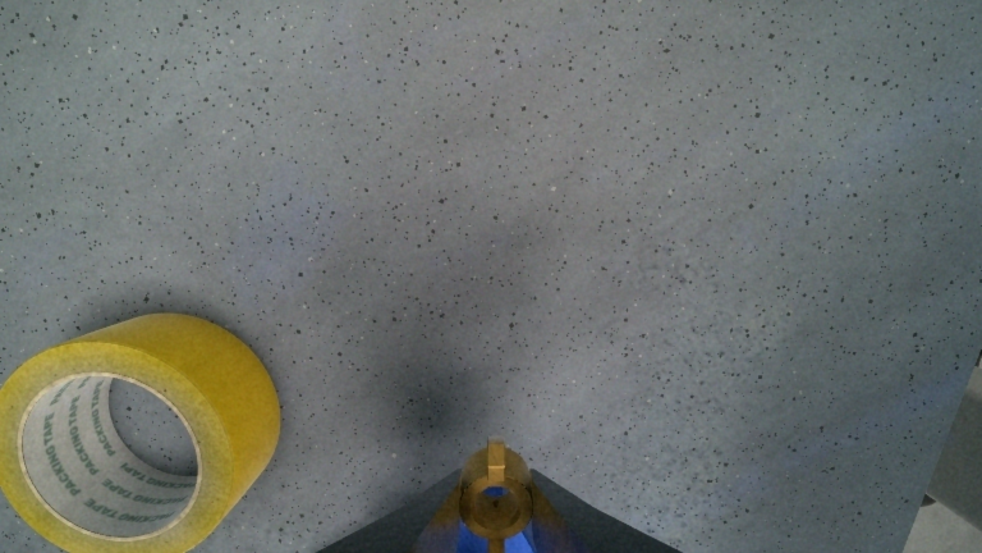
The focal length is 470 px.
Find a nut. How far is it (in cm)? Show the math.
Pixel: (482, 469)
Endpoints: (460, 494), (531, 494)
Size in the image = 531 − 460 = 71 px
Actual size ≈ 2.1 cm
Distance from the camera = focal length × actual size ÷ size in the image = 470 × 2.1 ÷ 71 = 13.9 cm
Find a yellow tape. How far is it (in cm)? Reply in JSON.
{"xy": [64, 405], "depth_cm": 21.8}
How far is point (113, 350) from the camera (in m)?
0.193
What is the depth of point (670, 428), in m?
0.246
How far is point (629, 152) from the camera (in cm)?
22.1
